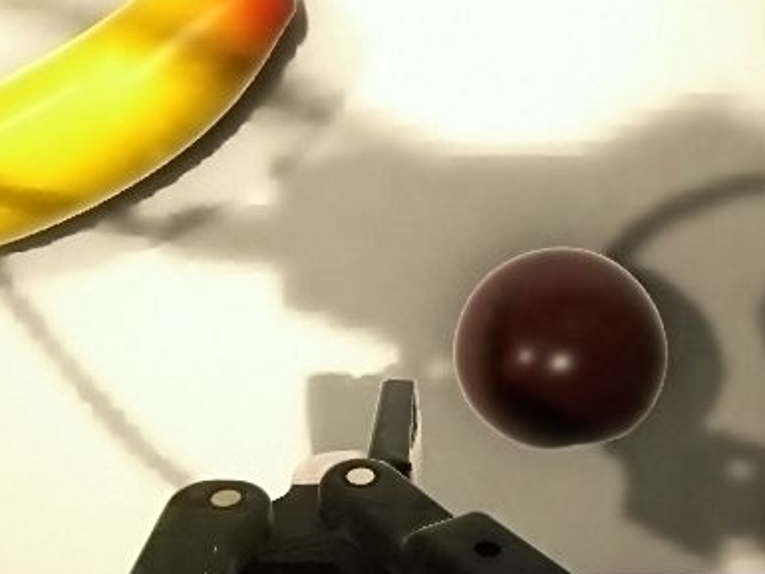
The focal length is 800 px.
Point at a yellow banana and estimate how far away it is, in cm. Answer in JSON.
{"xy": [140, 114], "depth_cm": 18.1}
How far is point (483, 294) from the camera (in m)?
0.200
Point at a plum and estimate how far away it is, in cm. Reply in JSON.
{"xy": [537, 320], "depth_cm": 18.8}
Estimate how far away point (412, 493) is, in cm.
11.2
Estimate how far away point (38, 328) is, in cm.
23.5
